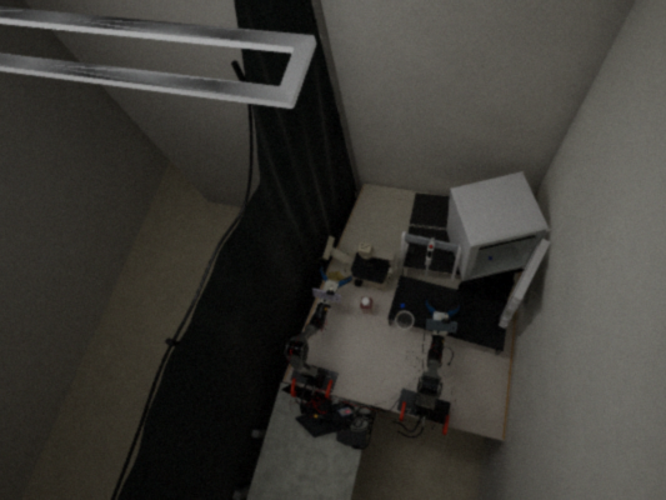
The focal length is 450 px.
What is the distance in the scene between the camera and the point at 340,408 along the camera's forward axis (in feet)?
7.616

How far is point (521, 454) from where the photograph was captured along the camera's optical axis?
1775 mm

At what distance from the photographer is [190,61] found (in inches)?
82.61

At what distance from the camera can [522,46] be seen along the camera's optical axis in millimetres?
1538

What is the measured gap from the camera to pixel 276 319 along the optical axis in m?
2.346

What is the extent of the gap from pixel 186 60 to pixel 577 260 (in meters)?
1.833

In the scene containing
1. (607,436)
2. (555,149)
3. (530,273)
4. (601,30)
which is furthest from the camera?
(555,149)

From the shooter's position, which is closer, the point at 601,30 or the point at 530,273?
the point at 601,30

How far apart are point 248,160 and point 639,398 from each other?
2.446 metres

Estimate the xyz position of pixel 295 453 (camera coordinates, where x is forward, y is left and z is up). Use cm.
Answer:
(231.3, 19.0, -103.1)

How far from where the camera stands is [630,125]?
1.173 meters

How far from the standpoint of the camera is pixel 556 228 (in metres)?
1.792

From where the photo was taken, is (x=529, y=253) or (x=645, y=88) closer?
(x=645, y=88)

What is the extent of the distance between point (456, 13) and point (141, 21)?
112.4cm

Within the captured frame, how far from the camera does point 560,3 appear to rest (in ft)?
4.449

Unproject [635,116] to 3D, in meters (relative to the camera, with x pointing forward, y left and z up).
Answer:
(1.148, -0.780, 0.343)

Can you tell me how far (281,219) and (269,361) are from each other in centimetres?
86.3

